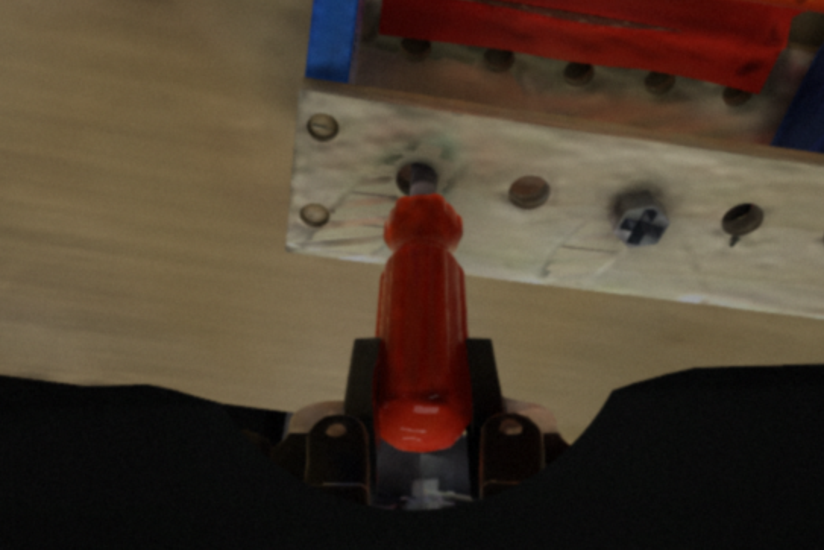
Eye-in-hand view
the grey toy bolt @ column 630, row 213 width across - 2.1 cm.
the grey toy bolt @ column 630, row 213 depth estimate - 25.3 cm.
